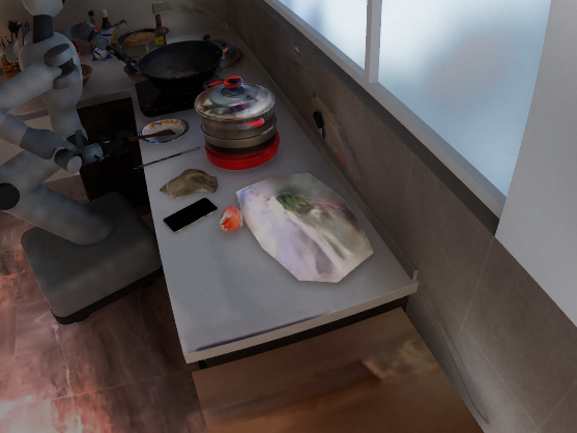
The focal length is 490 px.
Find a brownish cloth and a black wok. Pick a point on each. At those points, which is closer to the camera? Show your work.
Brownish cloth: pixel (191, 185), depth ≈ 152.3 cm
Black wok: pixel (184, 58), depth ≈ 209.5 cm
Comparison: 152.3 < 209.5
Answer: brownish cloth
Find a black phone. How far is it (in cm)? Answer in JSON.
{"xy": [197, 211], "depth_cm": 142.9}
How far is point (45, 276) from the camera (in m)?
1.867
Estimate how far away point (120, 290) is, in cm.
203.3
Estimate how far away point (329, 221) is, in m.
1.296
